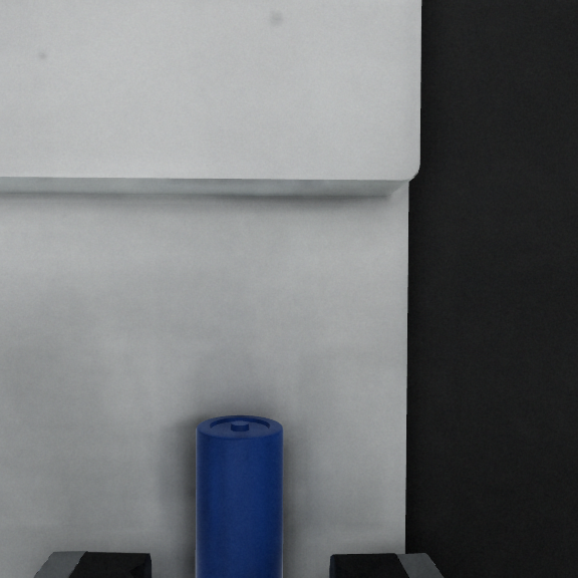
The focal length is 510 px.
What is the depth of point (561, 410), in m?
0.100
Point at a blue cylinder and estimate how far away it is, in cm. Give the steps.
Pixel: (224, 501)
Edge pixels: (195, 496), (282, 496)
Apparent size = 282 - 195 = 87 px
Physical size ≈ 1.4 cm
Depth = focal length × physical size / apparent size = 510 × 1.4 / 87 = 8.2 cm
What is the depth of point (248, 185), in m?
0.084
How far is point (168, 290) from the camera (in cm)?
9.4
